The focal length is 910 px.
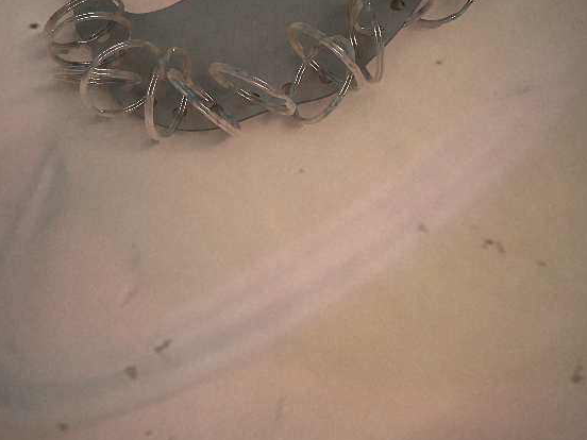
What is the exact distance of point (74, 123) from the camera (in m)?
0.235

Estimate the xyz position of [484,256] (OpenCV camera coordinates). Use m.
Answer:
(0.042, 0.008, 0.202)

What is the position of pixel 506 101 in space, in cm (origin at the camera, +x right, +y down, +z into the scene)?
(5.2, -2.9, 22.2)

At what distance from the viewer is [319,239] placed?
8.23 inches

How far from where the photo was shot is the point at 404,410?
18.6 centimetres

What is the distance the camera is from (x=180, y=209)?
21.8 cm

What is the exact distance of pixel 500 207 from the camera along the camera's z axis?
0.681ft

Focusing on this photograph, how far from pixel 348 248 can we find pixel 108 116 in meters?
0.070

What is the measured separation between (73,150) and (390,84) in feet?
0.269

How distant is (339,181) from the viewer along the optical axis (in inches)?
8.52

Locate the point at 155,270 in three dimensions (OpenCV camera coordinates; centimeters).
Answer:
(-3.2, 1.2, 21.0)

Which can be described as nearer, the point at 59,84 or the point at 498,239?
the point at 498,239

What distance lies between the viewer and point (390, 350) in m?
0.193

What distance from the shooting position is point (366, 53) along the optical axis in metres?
0.229

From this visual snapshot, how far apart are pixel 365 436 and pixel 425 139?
2.92 inches

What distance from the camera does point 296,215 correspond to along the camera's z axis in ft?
0.699

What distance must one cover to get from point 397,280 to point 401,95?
0.051 metres

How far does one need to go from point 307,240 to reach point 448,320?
0.121ft

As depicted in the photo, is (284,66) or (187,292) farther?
(284,66)
